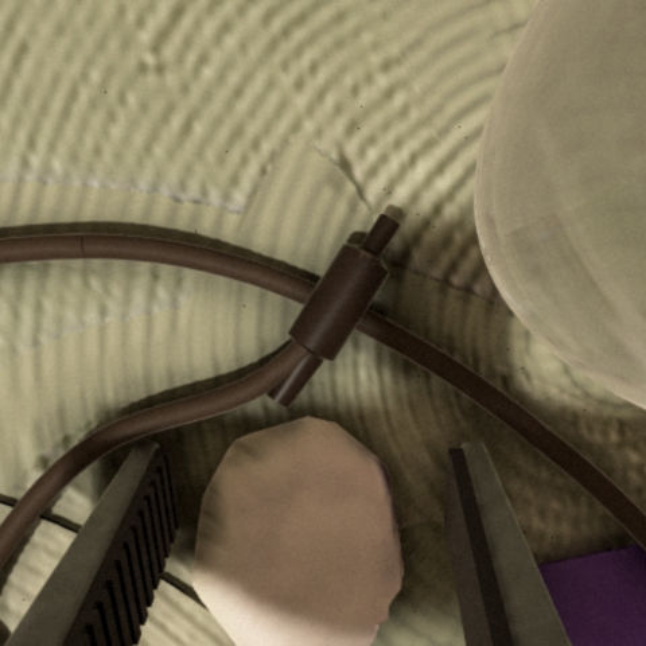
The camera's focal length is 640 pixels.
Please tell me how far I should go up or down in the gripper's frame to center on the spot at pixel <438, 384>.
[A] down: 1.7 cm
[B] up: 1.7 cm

B

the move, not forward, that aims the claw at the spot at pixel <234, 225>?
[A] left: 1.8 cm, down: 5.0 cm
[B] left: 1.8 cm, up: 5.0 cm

B

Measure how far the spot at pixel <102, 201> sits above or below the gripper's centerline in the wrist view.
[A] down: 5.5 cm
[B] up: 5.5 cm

B

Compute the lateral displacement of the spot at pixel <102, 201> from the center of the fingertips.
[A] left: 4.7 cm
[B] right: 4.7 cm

A

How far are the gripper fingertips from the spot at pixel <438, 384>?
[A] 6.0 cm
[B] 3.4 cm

B

